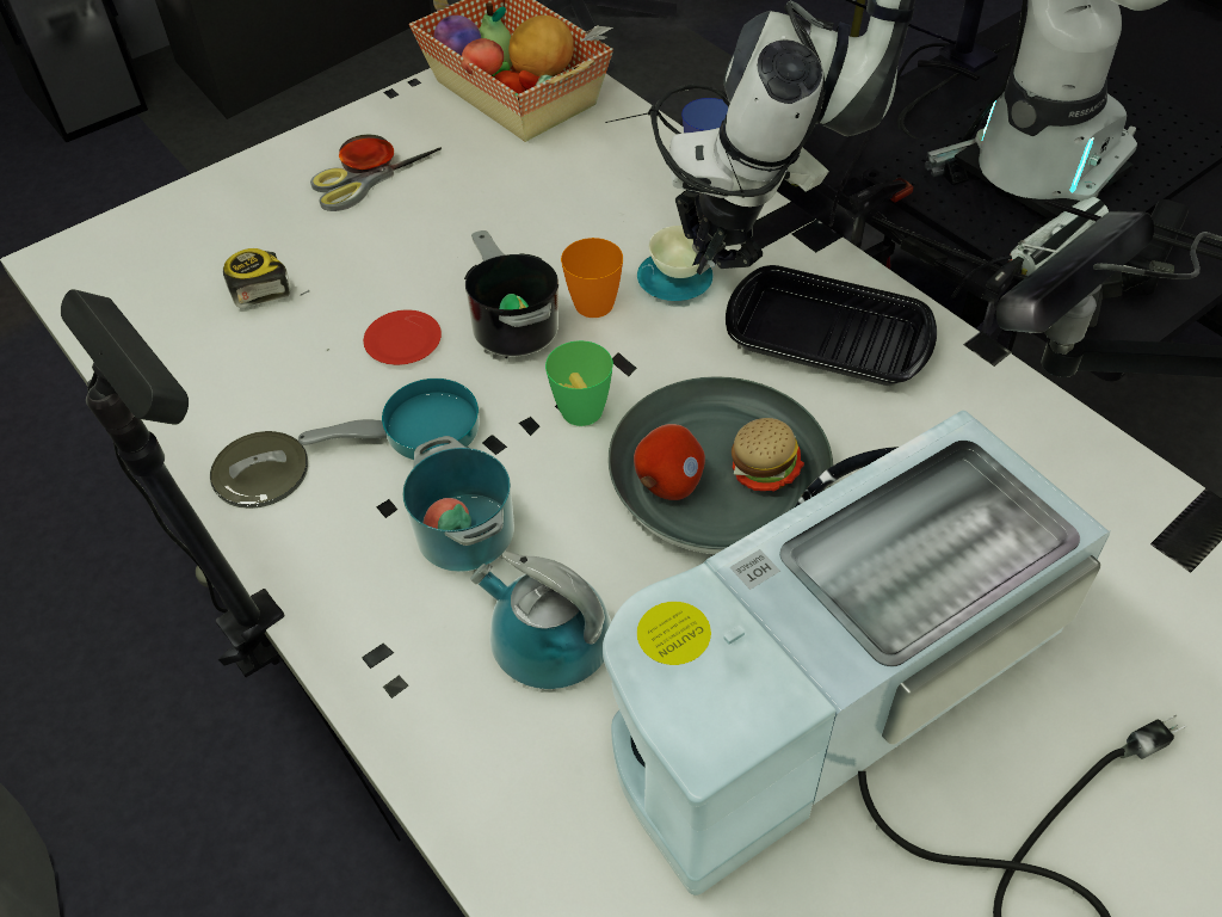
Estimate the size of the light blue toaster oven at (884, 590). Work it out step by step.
Actual size ≈ 47.8 cm
Edges: (618, 778), (1045, 477)
Size in the image = √((1045 − 618)² + (778 − 477)²) = 522 px
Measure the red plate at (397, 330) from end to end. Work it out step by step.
Actual size ≈ 10.0 cm
Edges: (362, 343), (441, 330)
Size in the image = √((441 − 362)² + (343 − 330)²) = 80 px
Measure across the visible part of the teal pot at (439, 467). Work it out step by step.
Actual size ≈ 11.7 cm
Edges: (409, 519), (510, 485)
Size in the image = √((510 − 409)² + (519 − 485)²) = 107 px
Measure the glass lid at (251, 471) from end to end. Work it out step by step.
Actual size ≈ 11.2 cm
Edges: (211, 485), (306, 453)
Size in the image = √((306 − 211)² + (485 − 453)²) = 100 px
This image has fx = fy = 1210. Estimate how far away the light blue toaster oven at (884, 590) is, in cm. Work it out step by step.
Distance = focal length × actual size ÷ size in the image = 1210 × 47.8 ÷ 522 = 110.8 cm
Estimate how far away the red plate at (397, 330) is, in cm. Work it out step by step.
Distance = focal length × actual size ÷ size in the image = 1210 × 10.0 ÷ 80 = 151.2 cm
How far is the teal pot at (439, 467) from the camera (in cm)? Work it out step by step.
Distance = focal length × actual size ÷ size in the image = 1210 × 11.7 ÷ 107 = 132.3 cm
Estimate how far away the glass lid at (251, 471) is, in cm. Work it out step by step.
Distance = focal length × actual size ÷ size in the image = 1210 × 11.2 ÷ 100 = 135.5 cm
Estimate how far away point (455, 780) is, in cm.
114.9
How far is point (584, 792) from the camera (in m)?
1.139
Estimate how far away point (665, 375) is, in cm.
148.3
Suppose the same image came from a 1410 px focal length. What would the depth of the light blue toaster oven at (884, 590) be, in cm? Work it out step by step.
Distance = focal length × actual size ÷ size in the image = 1410 × 47.8 ÷ 522 = 129.1 cm
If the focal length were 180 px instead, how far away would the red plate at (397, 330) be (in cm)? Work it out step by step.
Distance = focal length × actual size ÷ size in the image = 180 × 10.0 ÷ 80 = 22.5 cm
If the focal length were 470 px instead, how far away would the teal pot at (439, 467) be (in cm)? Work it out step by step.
Distance = focal length × actual size ÷ size in the image = 470 × 11.7 ÷ 107 = 51.4 cm
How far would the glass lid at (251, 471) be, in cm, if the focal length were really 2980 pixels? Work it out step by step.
Distance = focal length × actual size ÷ size in the image = 2980 × 11.2 ÷ 100 = 333.8 cm
